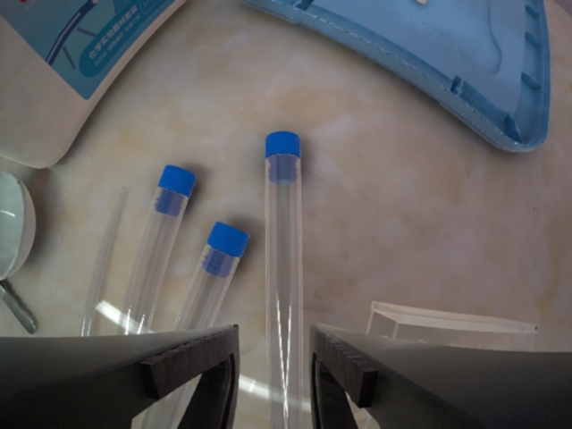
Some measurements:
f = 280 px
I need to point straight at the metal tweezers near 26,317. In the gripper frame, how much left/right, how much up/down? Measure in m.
0.153 m to the left; 0.023 m down.
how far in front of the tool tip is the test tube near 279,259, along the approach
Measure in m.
Around 0.026 m.
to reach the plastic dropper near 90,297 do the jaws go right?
No.
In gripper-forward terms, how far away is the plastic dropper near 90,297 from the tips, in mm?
Around 28 mm.
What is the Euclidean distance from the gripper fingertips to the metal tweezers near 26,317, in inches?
Around 6.2 in.
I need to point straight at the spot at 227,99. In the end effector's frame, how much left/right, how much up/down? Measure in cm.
2.7 cm to the left; 9.8 cm up.
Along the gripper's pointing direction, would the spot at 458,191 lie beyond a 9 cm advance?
No.
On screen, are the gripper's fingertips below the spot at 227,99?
Yes.
